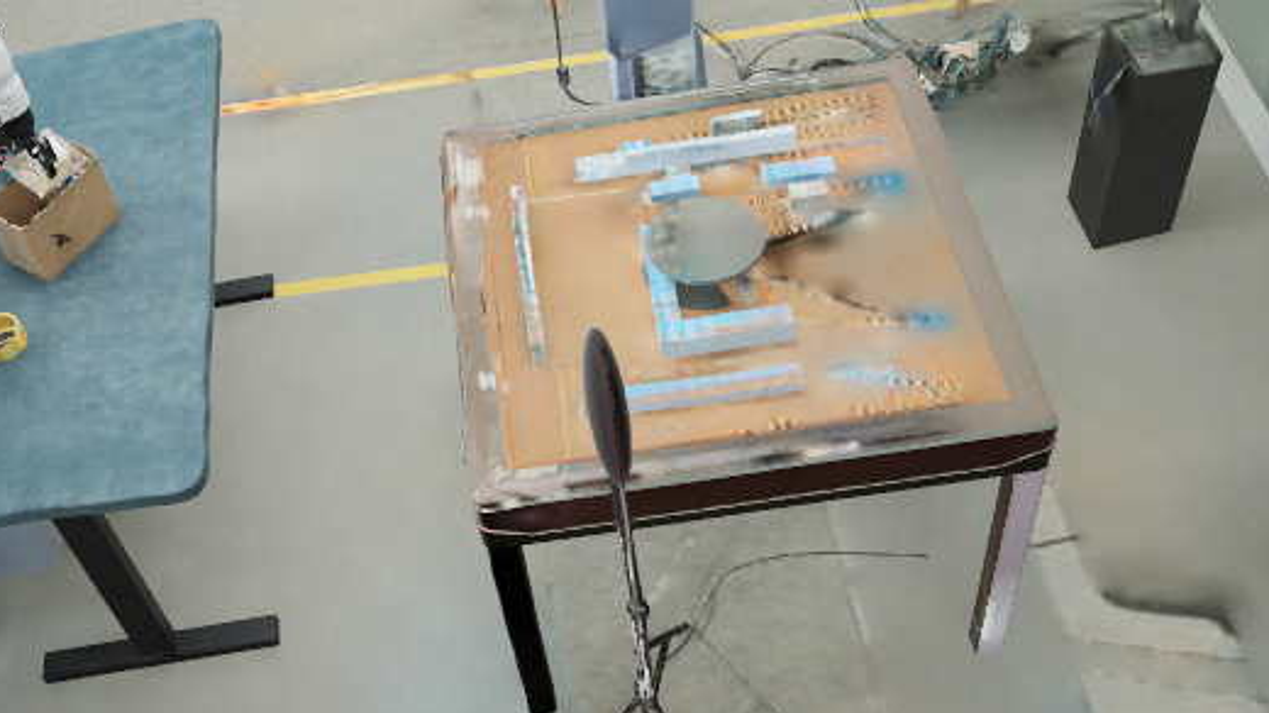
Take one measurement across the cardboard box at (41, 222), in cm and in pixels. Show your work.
Physical size: about 25.3 cm
Opposite edges: (1, 248), (106, 182)
Size in the image = sqrt((106 - 1)^2 + (248 - 182)^2) = 124 px
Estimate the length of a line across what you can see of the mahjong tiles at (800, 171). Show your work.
Physical size: about 14.2 cm
Opposite edges: (761, 176), (834, 167)
Size in the image = sqrt((834 - 761)^2 + (176 - 167)^2) = 74 px
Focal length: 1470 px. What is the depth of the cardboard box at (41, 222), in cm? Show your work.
Distance = focal length * physical size / size in the image = 1470 * 25.3 / 124 = 299.9 cm
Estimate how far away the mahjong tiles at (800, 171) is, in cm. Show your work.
Distance = focal length * physical size / size in the image = 1470 * 14.2 / 74 = 282.1 cm
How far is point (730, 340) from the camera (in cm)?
264.2
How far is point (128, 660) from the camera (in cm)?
330.5
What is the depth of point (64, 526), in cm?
290.2
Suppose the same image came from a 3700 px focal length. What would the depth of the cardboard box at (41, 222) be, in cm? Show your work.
Distance = focal length * physical size / size in the image = 3700 * 25.3 / 124 = 754.9 cm
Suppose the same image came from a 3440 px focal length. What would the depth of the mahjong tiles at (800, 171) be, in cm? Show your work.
Distance = focal length * physical size / size in the image = 3440 * 14.2 / 74 = 660.1 cm
